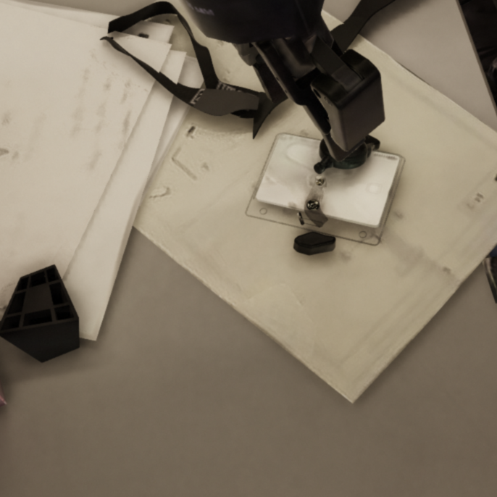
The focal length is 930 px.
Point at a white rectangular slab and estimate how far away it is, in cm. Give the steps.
Pixel: (364, 188)
Edges: (262, 169), (389, 212)
Apparent size = √((389 - 262)² + (212 - 169)²) = 134 px
Real size ≈ 8.8 cm
Distance from the camera = focal length × real size / apparent size = 930 × 8.8 / 134 = 61.1 cm
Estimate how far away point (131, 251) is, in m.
0.592
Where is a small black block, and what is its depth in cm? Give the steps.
Pixel: (40, 314)
Edges: (18, 279), (51, 359)
Apparent size = √((51 - 18)² + (359 - 279)²) = 87 px
Real size ≈ 5.1 cm
Distance from the camera = focal length × real size / apparent size = 930 × 5.1 / 87 = 54.5 cm
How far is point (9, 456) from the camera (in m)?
0.534
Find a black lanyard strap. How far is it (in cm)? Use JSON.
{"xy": [247, 107], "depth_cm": 62.1}
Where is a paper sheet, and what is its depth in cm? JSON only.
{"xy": [90, 303], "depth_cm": 57.1}
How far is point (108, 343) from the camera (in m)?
0.564
